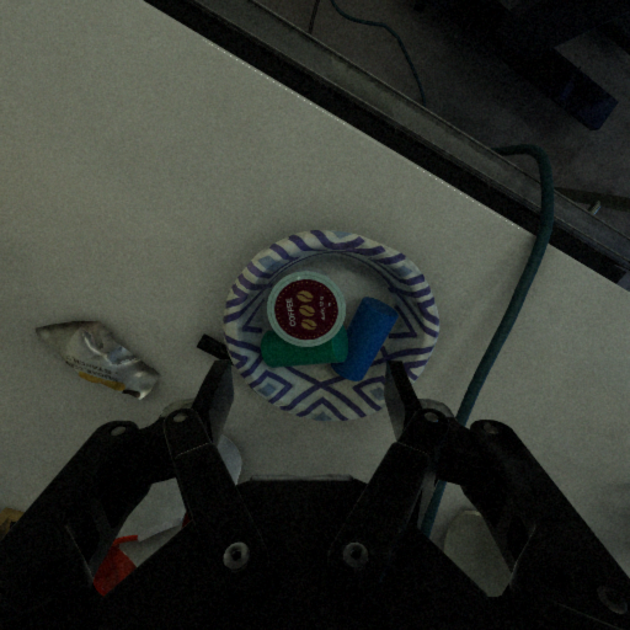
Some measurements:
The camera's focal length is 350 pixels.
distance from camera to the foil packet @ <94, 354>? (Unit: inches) 10.5 inches
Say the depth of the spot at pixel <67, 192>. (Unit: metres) 0.238 metres
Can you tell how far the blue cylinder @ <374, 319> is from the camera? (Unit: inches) 9.6 inches
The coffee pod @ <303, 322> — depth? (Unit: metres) 0.224 metres
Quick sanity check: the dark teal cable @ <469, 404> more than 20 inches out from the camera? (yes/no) No
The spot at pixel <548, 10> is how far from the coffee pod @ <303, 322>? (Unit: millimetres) 874 millimetres
